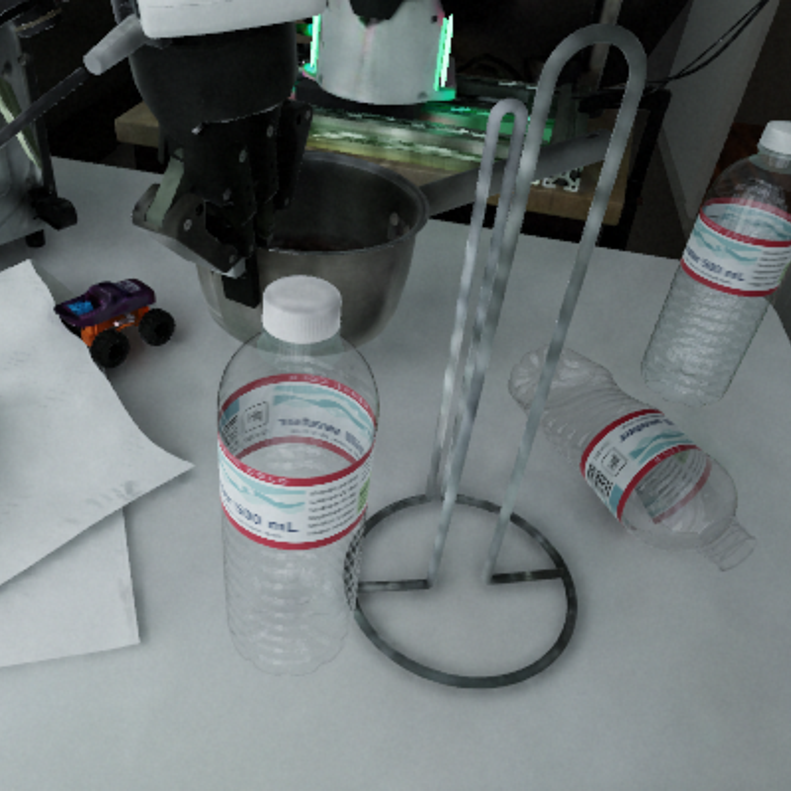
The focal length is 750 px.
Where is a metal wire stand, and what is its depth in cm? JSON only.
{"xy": [505, 252], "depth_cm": 27.9}
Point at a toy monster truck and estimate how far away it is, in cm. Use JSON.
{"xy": [103, 303], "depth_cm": 52.0}
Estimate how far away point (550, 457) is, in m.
0.496
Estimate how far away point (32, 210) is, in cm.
62.5
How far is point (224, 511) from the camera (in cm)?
30.7
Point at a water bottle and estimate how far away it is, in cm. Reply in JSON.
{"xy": [291, 540], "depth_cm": 29.2}
